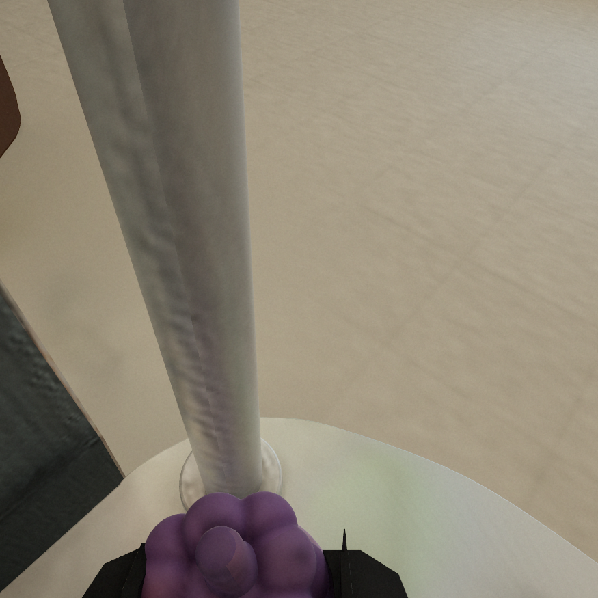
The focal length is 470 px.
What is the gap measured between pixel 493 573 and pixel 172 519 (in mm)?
134

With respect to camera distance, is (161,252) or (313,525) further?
(313,525)

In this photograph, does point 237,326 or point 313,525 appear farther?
point 313,525

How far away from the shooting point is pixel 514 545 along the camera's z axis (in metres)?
0.18

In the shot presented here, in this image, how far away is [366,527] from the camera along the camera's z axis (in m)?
0.18

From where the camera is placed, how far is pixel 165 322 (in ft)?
0.31

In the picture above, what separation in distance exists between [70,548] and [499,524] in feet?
0.54

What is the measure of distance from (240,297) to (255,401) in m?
0.05

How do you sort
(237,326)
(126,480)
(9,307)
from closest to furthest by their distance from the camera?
1. (237,326)
2. (9,307)
3. (126,480)

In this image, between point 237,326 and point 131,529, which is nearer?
point 237,326

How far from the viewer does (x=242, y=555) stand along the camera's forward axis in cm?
8.5

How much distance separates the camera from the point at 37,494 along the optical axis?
24.9 cm

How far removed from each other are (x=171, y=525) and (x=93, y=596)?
0.02m

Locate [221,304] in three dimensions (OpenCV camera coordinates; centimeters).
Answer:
(-1.5, 0.1, 9.1)

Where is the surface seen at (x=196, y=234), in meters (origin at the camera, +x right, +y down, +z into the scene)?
(-0.017, -0.010, 0.076)

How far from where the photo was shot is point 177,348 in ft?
0.33

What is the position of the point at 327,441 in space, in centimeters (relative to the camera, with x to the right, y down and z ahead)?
(1.2, 6.2, 20.7)

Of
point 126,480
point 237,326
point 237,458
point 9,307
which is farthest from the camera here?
point 126,480

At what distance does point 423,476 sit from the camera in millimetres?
198

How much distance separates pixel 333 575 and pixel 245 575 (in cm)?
2.1

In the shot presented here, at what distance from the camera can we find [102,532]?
0.588 feet

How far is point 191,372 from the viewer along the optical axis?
10.7 centimetres

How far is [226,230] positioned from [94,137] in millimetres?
24
